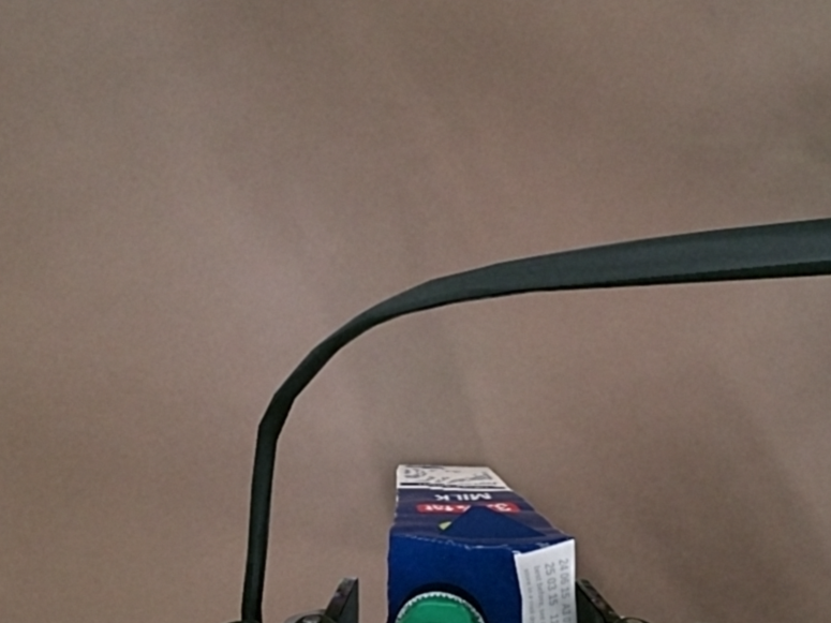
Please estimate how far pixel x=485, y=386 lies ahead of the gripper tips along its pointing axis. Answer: About 169 mm, forward only.
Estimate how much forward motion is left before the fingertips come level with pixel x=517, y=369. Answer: Estimated 170 mm.
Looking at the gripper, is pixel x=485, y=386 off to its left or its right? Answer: For pixel x=485, y=386, it's right.
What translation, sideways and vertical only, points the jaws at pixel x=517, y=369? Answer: Shift 57 mm to the right and 113 mm up.
